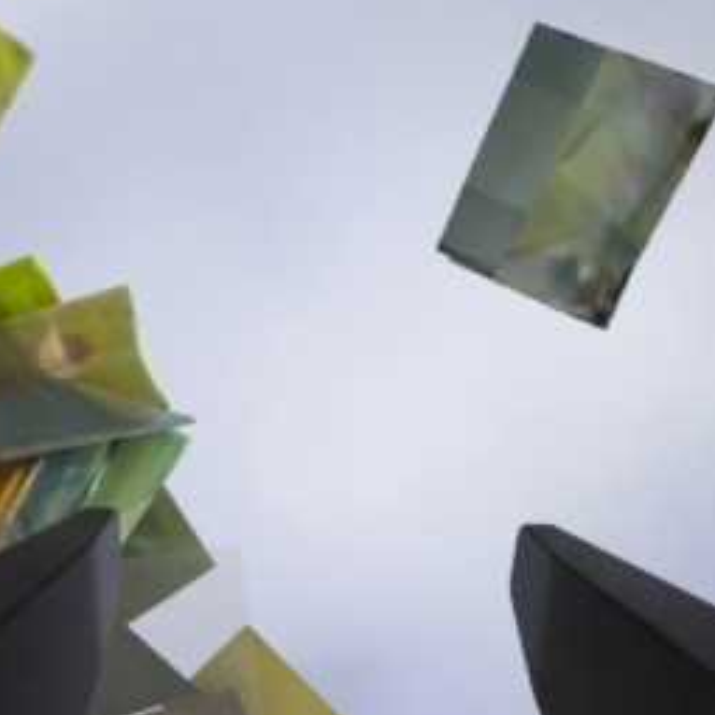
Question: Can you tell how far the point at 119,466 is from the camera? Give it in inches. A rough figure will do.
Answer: 7 inches.

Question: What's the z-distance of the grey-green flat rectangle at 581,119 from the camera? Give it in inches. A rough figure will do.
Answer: 7 inches.

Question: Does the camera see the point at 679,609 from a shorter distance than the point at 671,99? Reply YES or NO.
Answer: YES.

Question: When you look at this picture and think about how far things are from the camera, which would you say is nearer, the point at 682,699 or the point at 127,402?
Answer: The point at 682,699.

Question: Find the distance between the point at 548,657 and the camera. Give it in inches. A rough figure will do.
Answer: 4 inches.

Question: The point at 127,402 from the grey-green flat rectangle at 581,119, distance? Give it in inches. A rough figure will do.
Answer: 4 inches.

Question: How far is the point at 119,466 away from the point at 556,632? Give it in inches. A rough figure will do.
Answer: 4 inches.

